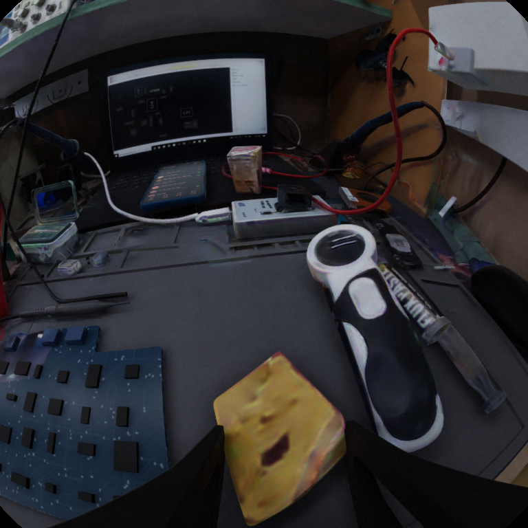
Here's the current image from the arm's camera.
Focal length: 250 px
Q1. What planar move lines the claw up with the flux paste syringe seen at column 461, row 350, no forward motion, in inches?
A1. right 4.0 in, then up 0.6 in

Q2. Is the gripper's aim off the white chip programmer seen at column 269, row 213 by no more than 2 in?
A2. no

Q3. Approach-axis distance from fingertips to the white chip programmer seen at column 269, row 213, please. Give it in inches.
A3. 6.0 in

